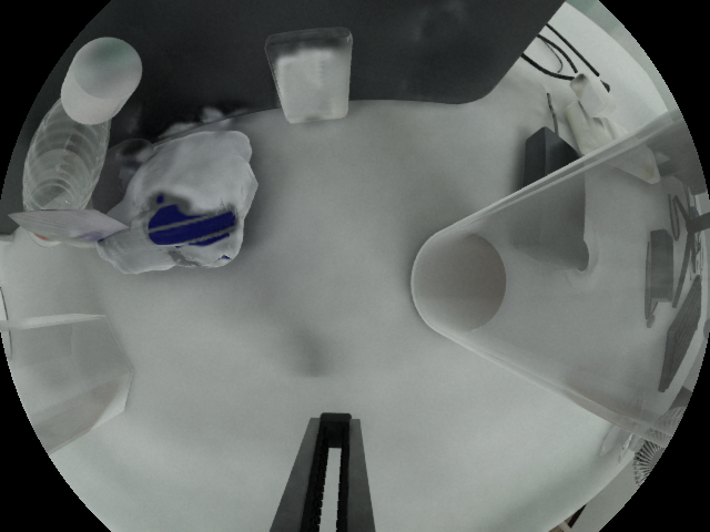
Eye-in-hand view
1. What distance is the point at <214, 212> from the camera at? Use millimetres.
104 millimetres
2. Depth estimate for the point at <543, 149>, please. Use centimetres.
13.0 centimetres
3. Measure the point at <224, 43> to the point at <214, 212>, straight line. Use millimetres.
87 millimetres
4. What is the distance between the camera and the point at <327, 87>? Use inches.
4.4 inches
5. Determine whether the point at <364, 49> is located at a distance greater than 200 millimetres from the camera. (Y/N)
N
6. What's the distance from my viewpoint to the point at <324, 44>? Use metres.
0.081 metres
